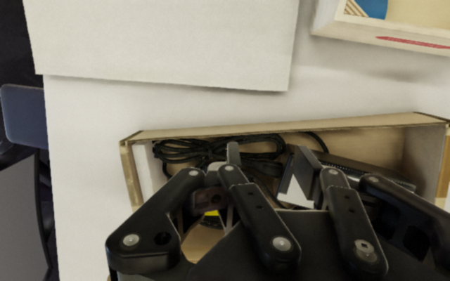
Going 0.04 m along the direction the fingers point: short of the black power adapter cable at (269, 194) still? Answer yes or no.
No
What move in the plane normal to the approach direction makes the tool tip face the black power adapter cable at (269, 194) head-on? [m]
0.011 m to the right; 0.050 m down
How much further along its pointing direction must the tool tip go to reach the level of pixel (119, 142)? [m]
0.030 m
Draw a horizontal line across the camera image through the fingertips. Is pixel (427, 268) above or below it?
Below
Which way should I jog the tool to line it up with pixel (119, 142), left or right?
Left
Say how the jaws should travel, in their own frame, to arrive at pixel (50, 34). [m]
0.180 m to the left; 0.082 m up; 0.072 m forward
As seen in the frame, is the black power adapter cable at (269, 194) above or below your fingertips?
Below
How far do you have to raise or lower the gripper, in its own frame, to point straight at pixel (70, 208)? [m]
0.104 m down
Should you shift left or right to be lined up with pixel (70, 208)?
Left
